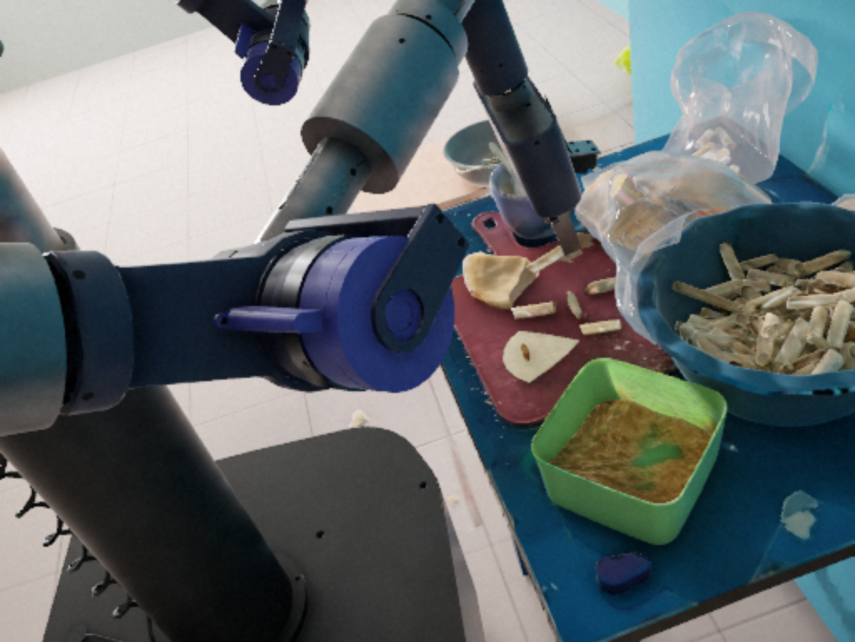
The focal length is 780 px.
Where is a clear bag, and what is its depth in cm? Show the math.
Position in the image: (723, 77)
Endpoints: (673, 67), (792, 109)
Span in pixels = sqrt((792 - 673)**2 + (109 - 67)**2) = 126 px
True span ~ 13.9 cm
Depth = focal length * true span / span in pixels = 780 * 13.9 / 126 = 86.0 cm
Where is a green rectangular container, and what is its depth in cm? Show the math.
Position in the image: (650, 525)
Endpoints: (551, 412), (707, 477)
Span in pixels = sqrt((707 - 551)**2 + (477 - 412)**2) = 169 px
True span ~ 13.0 cm
Depth = focal length * true span / span in pixels = 780 * 13.0 / 169 = 60.0 cm
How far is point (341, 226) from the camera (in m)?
0.423
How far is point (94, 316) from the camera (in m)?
0.307
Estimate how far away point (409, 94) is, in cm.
49.4
